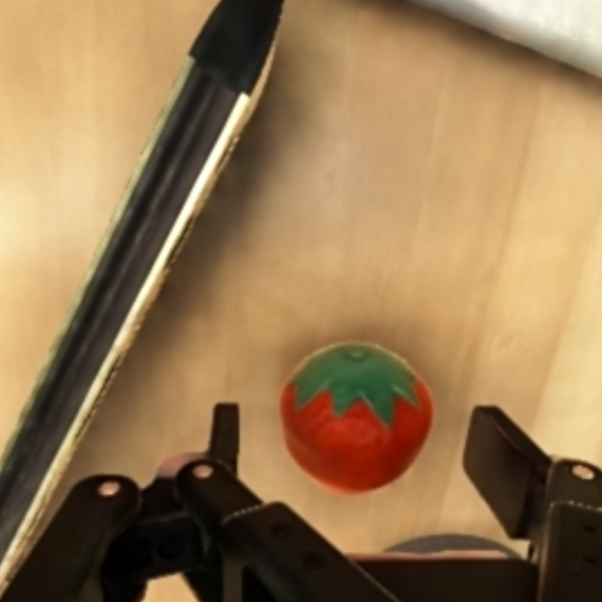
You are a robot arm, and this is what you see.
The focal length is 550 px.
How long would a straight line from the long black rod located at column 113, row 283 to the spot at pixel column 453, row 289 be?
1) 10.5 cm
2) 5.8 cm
1
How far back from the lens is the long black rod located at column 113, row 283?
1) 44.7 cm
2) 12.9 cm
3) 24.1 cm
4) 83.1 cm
2
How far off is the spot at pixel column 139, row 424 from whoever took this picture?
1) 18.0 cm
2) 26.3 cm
1
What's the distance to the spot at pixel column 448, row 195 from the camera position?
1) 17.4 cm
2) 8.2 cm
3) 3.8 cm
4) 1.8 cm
1
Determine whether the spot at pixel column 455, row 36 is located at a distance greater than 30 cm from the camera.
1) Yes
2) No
2
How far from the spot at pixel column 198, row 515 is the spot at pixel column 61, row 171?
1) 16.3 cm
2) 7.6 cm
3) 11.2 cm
3
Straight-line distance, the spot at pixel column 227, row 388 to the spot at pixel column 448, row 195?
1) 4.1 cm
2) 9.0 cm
2
